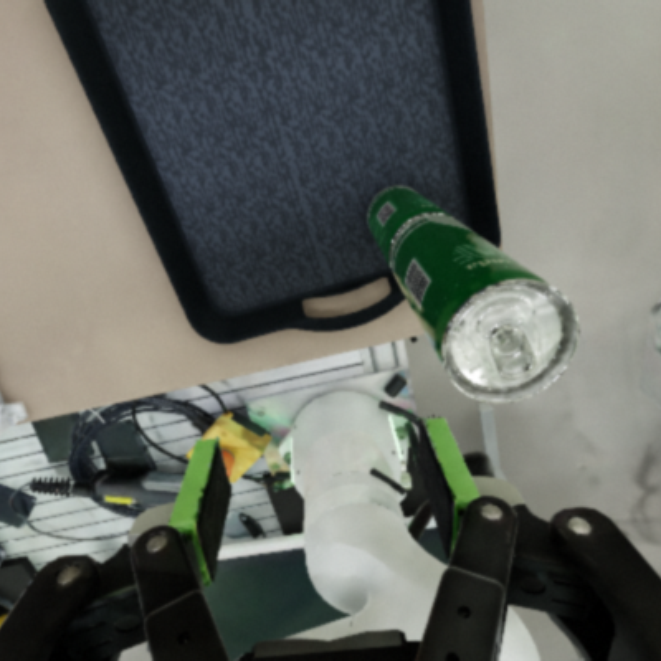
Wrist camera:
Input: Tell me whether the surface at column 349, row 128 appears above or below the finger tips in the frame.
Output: Above.
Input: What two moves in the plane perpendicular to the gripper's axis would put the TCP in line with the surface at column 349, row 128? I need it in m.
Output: 0.029m to the right; 0.098m up.
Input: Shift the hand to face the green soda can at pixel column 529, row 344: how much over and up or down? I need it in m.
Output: 0.080m to the right; 0.025m up.
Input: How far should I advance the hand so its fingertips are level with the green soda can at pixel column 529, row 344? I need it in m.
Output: 0.026m.
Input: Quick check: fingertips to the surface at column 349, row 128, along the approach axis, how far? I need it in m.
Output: 0.287m.
